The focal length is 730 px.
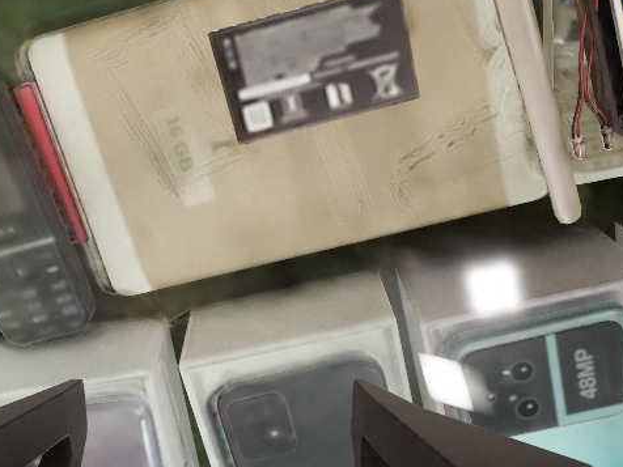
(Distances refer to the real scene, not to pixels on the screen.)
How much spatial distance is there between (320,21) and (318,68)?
0.013m

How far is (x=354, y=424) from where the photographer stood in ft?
0.547

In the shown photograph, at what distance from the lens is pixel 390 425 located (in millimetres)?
129

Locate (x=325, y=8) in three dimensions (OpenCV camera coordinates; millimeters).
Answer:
(3, -61, 199)

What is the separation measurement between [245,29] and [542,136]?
3.57 inches

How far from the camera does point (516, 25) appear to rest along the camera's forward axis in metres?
0.205

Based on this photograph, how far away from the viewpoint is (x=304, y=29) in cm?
20.1

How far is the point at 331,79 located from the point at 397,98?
0.063 feet

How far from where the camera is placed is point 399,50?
0.204 meters

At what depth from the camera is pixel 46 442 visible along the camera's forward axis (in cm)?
13.5

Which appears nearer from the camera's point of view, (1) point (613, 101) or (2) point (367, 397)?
(2) point (367, 397)

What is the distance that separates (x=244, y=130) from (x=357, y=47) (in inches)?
1.53

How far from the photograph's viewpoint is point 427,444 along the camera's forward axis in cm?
10.8

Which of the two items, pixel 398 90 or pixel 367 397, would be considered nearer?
pixel 367 397

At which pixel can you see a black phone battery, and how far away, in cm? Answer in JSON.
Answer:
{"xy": [323, 72], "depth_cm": 20.5}

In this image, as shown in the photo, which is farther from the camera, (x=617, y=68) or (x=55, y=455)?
(x=617, y=68)

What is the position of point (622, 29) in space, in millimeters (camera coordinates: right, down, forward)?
(82, -54, 202)

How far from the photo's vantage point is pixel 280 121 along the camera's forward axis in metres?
0.209
